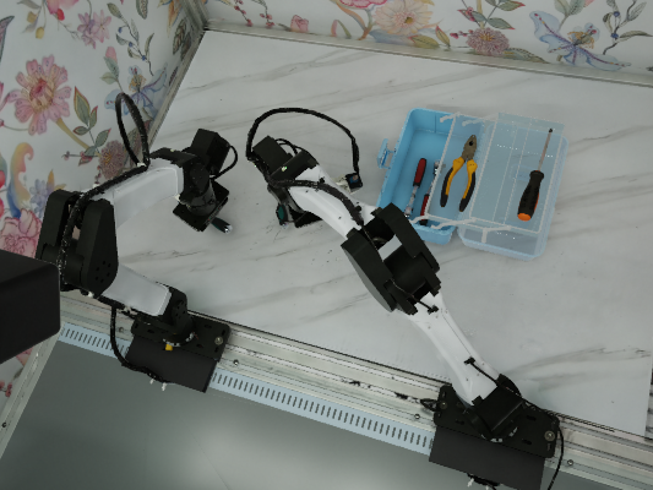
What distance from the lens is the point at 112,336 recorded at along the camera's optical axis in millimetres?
1177

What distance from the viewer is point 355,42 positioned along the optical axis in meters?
1.43

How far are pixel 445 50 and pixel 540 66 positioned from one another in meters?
0.22

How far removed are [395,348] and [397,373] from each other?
46 millimetres

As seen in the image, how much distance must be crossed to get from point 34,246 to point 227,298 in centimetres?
40.2

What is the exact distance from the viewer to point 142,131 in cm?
91.2

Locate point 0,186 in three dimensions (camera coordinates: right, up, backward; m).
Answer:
(-0.596, 0.107, -1.083)

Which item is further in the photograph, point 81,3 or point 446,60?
point 446,60

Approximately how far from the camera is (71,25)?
115.5cm

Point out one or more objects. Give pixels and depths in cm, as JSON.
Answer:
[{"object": "light blue tool box", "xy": [507, 179], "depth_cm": 108.5}]

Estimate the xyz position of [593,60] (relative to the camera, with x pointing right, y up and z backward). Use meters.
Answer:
(0.574, 0.396, -1.273)

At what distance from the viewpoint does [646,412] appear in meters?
0.99

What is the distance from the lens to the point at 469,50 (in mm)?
1358

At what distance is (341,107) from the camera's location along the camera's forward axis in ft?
4.40

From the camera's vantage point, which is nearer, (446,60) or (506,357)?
(506,357)

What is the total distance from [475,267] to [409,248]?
0.39m

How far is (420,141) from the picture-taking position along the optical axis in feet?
4.16

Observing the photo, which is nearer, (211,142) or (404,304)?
(404,304)
